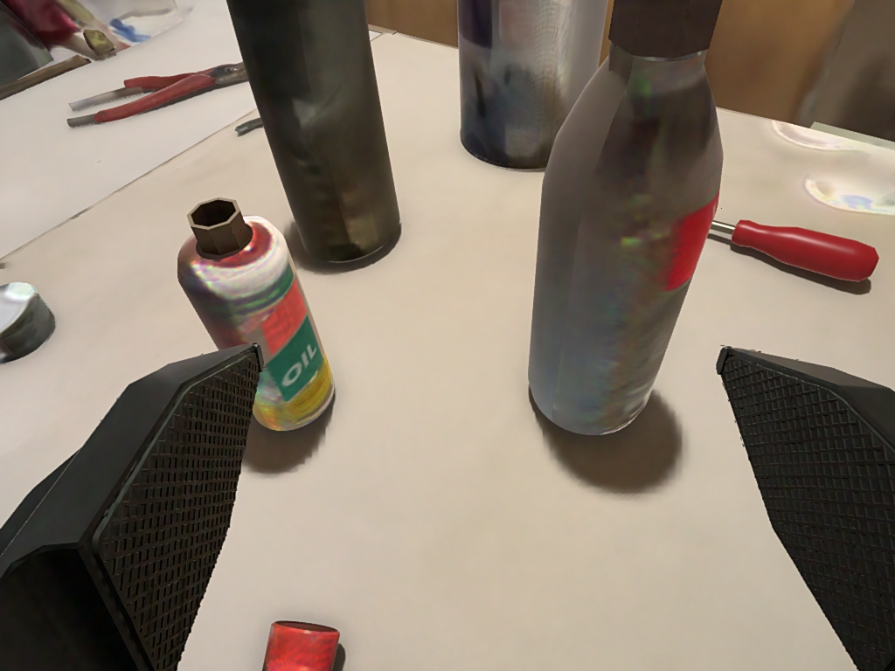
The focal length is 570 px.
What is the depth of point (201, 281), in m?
0.22
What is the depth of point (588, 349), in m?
0.23
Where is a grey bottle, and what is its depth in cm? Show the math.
Pixel: (628, 248)
Endpoints: (541, 204), (711, 224)
Apparent size = √((711 - 541)² + (224 - 204)²) = 171 px
Physical size ≈ 5.8 cm
Distance from the camera = focal length · physical size / apparent size = 570 · 5.8 / 171 = 19.3 cm
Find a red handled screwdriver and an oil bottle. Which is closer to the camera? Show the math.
Red handled screwdriver: at (856, 261), depth ≈ 33.1 cm
Oil bottle: at (246, 269), depth ≈ 21.8 cm
Compare the depths: 21.8 < 33.1
Closer to the camera: oil bottle
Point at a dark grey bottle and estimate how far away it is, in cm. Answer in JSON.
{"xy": [321, 58], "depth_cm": 29.1}
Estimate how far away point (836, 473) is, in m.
0.07
